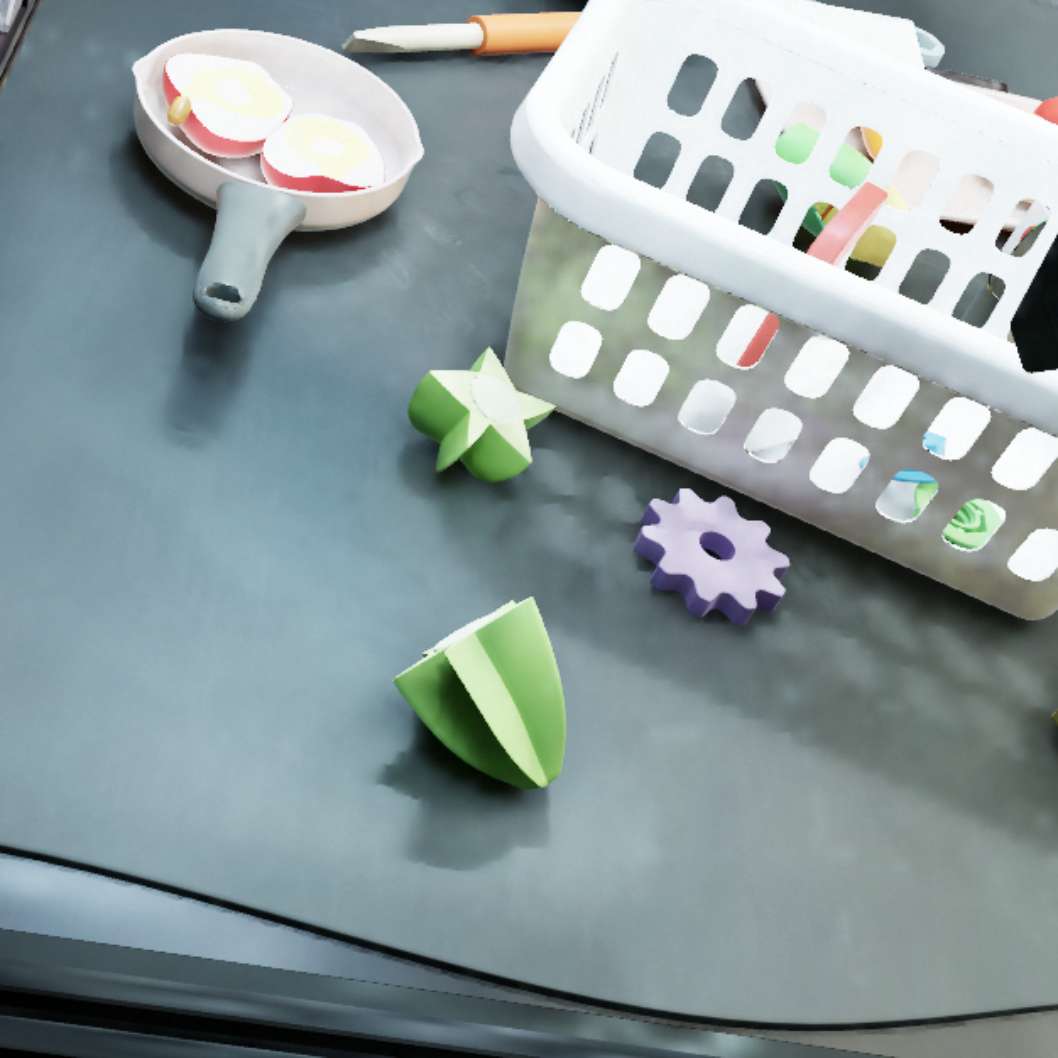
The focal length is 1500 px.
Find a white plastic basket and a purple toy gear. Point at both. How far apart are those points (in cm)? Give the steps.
White plastic basket: at (588, 318), depth ≈ 52.0 cm
Purple toy gear: at (739, 587), depth ≈ 50.3 cm
Gap across the image ≈ 10.2 cm
Depth gap = 52.0 - 50.3 = 1.7 cm
Straight-line distance = sqrt(gap across the image^2 + depth gap^2) = sqrt(10.2^2 + 1.7^2) = 10.3 cm
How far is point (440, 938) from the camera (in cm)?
38.3
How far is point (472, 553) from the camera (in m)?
0.493
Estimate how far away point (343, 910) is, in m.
0.382
